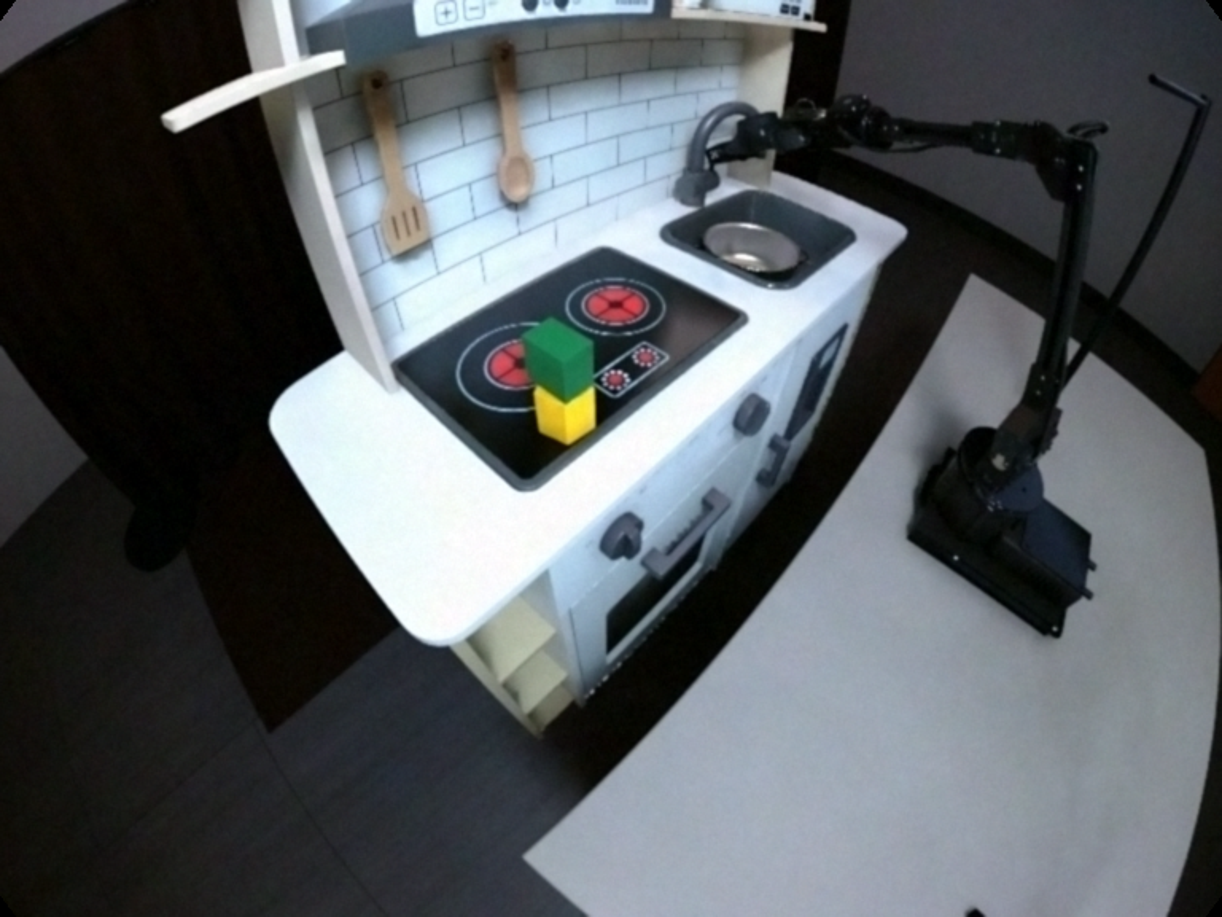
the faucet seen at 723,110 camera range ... 21 inches
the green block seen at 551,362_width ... 2 inches
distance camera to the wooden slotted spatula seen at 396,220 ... 14 inches
